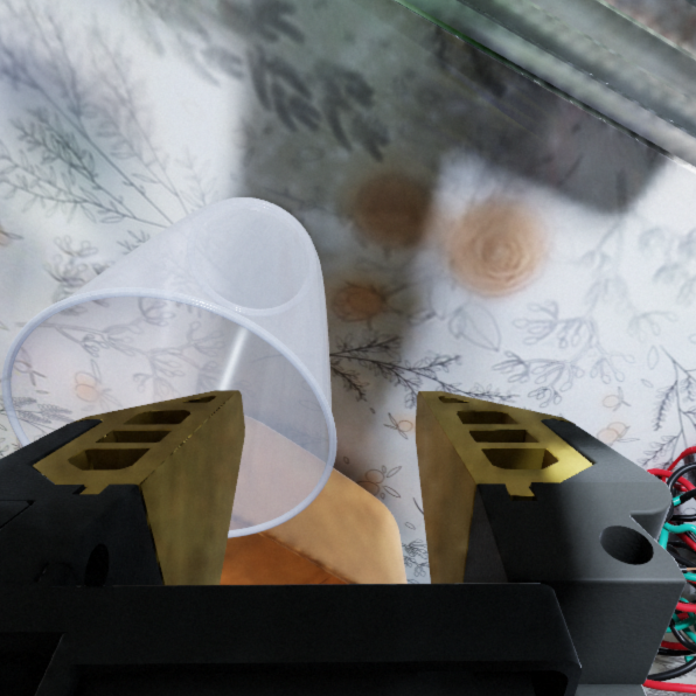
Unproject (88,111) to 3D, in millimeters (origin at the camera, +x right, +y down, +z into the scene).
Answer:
(-86, -78, 197)

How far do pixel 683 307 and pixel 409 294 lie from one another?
0.104 metres

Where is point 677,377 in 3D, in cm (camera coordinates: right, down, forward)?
(13.6, 1.2, 24.0)

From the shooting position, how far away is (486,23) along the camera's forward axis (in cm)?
19.0

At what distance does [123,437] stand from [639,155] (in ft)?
0.583

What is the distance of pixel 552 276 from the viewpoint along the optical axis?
21.8cm

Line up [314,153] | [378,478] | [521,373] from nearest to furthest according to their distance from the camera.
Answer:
[314,153], [521,373], [378,478]

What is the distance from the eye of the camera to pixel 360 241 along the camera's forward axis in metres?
0.216

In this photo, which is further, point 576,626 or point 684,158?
point 684,158

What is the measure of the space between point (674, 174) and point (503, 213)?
0.182 ft

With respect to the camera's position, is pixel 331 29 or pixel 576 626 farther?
pixel 331 29

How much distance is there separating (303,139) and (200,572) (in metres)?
0.142

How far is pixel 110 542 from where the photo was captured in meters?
0.072

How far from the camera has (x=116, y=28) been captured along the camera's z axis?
0.182m

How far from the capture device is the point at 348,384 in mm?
256

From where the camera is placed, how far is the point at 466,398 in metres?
0.129

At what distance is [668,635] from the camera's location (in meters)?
0.347

